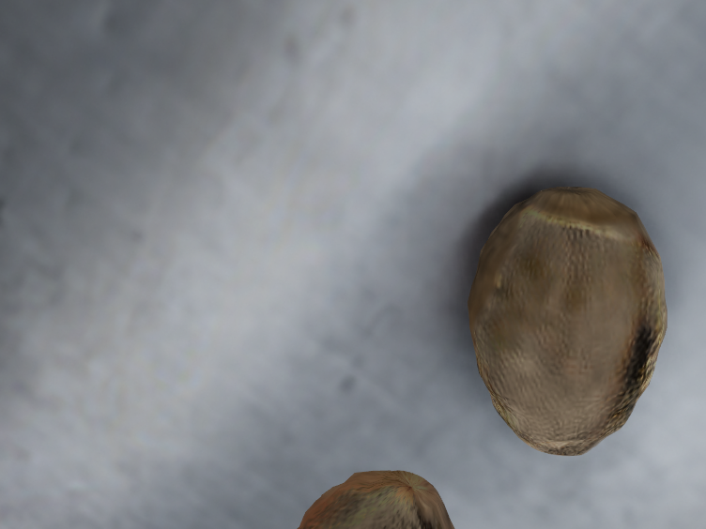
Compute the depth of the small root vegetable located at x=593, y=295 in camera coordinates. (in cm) It's about 12.5cm away.
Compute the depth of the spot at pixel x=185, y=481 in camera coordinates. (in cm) It's about 19.6cm away.
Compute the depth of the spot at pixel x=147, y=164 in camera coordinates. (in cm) It's about 16.4cm away.
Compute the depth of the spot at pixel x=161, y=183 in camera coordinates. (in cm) It's about 16.5cm away.
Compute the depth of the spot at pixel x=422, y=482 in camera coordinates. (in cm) It's about 9.3cm away.
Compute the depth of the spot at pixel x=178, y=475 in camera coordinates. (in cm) It's about 19.6cm away.
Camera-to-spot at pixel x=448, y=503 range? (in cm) The camera is 18.9cm from the spot at pixel x=448, y=503.
